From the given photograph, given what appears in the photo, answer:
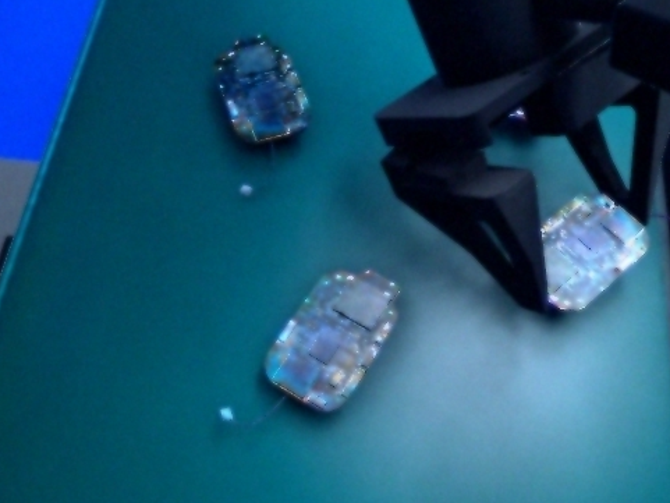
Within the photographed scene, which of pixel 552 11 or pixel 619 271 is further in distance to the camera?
pixel 619 271

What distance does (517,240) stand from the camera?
276 mm

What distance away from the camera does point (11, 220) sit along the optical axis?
0.996 metres

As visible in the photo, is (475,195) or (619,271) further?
(619,271)

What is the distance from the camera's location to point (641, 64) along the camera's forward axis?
0.720ft

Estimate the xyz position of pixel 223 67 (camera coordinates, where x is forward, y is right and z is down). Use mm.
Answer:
(388, -57, -95)

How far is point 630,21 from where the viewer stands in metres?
0.214

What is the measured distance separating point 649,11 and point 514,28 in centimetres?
5.9

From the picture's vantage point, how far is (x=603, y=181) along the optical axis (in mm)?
343

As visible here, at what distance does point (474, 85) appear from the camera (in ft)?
0.911

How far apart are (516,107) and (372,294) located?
0.100 m

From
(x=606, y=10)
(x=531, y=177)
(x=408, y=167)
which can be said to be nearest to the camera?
(x=606, y=10)

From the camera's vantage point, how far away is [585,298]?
322 millimetres

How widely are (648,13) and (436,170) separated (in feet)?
0.317

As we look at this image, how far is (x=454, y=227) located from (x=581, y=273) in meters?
0.063

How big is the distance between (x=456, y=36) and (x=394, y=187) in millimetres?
67

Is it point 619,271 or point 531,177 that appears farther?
point 619,271

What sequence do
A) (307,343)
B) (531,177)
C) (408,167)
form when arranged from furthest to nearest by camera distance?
(307,343), (408,167), (531,177)

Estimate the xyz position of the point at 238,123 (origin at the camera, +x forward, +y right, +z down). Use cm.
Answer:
(37.1, -4.7, -6.3)

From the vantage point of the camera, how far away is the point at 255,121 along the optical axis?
0.369 m

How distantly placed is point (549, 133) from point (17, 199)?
89.1 cm

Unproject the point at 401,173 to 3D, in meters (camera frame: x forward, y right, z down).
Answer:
(0.300, 0.027, -0.031)

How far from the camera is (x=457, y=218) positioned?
0.314m
